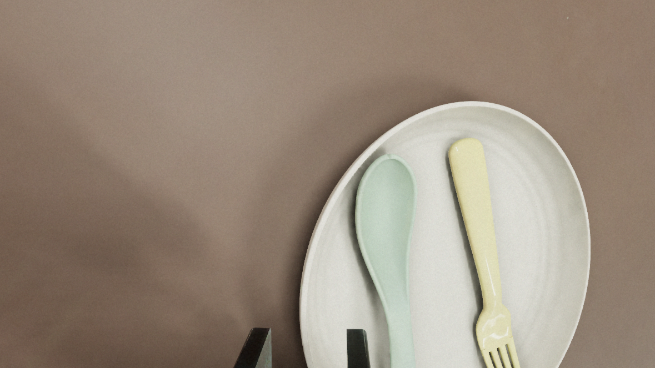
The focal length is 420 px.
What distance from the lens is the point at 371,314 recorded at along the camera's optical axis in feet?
0.760

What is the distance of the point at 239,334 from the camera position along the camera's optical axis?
0.688 ft

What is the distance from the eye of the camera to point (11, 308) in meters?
0.171

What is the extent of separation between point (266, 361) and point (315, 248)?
2.17 inches

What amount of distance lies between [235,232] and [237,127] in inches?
1.99

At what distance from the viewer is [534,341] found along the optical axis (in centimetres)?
27.6

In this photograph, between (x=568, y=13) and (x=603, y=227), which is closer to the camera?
(x=568, y=13)

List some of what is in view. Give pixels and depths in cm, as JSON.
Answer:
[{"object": "yellow fork", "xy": [463, 161], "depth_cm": 23.7}, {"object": "light green spoon", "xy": [396, 210], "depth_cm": 22.6}]

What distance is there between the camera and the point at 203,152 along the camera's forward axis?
19.5 cm

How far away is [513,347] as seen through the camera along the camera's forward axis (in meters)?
0.266

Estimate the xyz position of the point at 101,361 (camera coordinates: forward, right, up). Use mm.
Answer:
(186, -98, -77)

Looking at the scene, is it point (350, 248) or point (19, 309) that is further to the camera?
point (350, 248)

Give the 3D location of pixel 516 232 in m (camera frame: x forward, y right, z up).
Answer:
(0.270, 0.122, -0.032)

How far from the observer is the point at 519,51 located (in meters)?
0.266

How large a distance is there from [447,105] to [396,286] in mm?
98

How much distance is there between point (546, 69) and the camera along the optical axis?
277 millimetres

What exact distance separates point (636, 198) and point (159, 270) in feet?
1.154

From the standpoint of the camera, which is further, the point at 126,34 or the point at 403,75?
the point at 403,75
